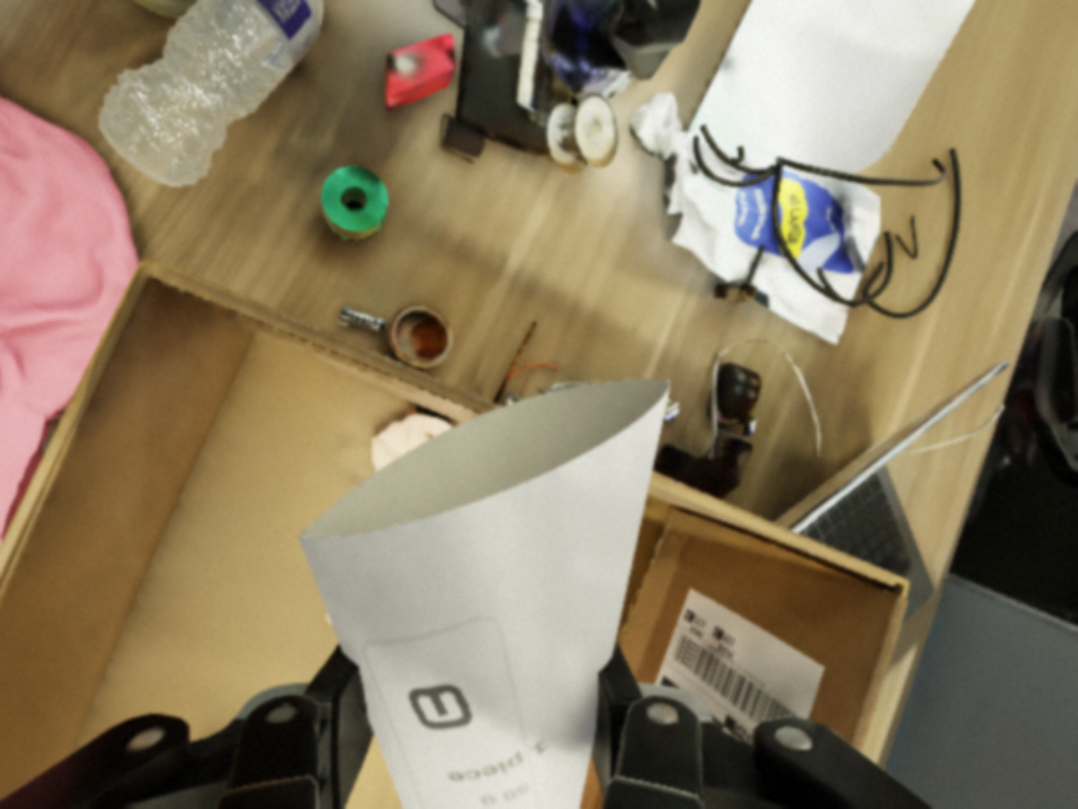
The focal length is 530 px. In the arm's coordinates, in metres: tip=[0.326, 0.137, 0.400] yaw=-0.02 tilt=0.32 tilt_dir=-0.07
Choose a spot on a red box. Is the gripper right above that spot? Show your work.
Red box: at (405, 69)
Where the gripper would land: (376, 458)
Error right in the image ~ 0.021 m
Error up in the image ~ 0.308 m
Image right, in the arm's axes = (cos(yaw), sin(yaw)) = (cos(-0.02), sin(-0.02)) = (1.000, -0.020)
Image up, in the arm's axes = (-sin(yaw), cos(yaw)) = (0.020, 1.000)
Move = error right * image right + error up * image up = 0.021 * (1.000, -0.020) + 0.308 * (0.020, 1.000) = (0.027, 0.308) m
New position = tip + move = (0.326, 0.137) + (0.027, 0.308) = (0.353, 0.445) m
Distance to move = sqrt(0.027**2 + 0.308**2) = 0.309 m
Lined up (within 0.02 m)? 0.309 >= 0.02, so no
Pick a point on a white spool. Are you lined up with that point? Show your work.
White spool: at (590, 130)
Where the gripper would land: (376, 458)
Error right in the image ~ 0.174 m
Error up in the image ~ 0.275 m
Image right, in the arm's axes = (cos(yaw), sin(yaw)) = (cos(-0.02), sin(-0.02)) = (1.000, -0.020)
Image up, in the arm's axes = (-sin(yaw), cos(yaw)) = (0.020, 1.000)
Move = error right * image right + error up * image up = 0.174 * (1.000, -0.020) + 0.275 * (0.020, 1.000) = (0.179, 0.272) m
New position = tip + move = (0.326, 0.137) + (0.179, 0.272) = (0.505, 0.409) m
Distance to move = sqrt(0.179**2 + 0.272**2) = 0.326 m
Lined up (within 0.02 m)? 0.326 >= 0.02, so no
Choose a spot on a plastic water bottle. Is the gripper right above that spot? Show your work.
Plastic water bottle: at (214, 72)
Where the gripper would land: (376, 458)
Error right in the image ~ -0.107 m
Error up in the image ~ 0.267 m
Image right, in the arm's axes = (cos(yaw), sin(yaw)) = (cos(-0.02), sin(-0.02)) = (1.000, -0.020)
Image up, in the arm's axes = (-sin(yaw), cos(yaw)) = (0.020, 1.000)
Move = error right * image right + error up * image up = -0.107 * (1.000, -0.020) + 0.267 * (0.020, 1.000) = (-0.102, 0.269) m
New position = tip + move = (0.326, 0.137) + (-0.102, 0.269) = (0.224, 0.406) m
Distance to move = sqrt((-0.102)**2 + 0.269**2) = 0.288 m
Lined up (within 0.02 m)? 0.288 >= 0.02, so no
